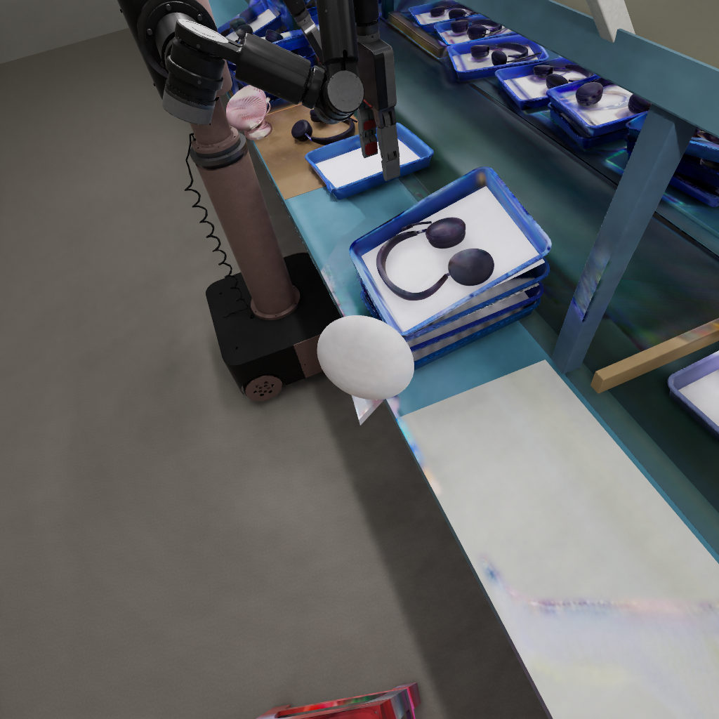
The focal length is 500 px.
The range from the camera to the spot at <424, 585> is 1.44 m.
From where the picture was taken, the blue tray seen at <575, 135> is about 1.38 m away.
The camera is separated from the black headset seen at <585, 96> by 1.37 m.
Ranking the spot at <251, 50> and the spot at <234, 401> by depth, the farther comes out as the spot at <234, 401>.
From the lens, the spot at <194, 450> is about 1.84 m away.
Along the depth axis, the spot at <189, 382> lies beyond the spot at <114, 702> by 0.69 m.
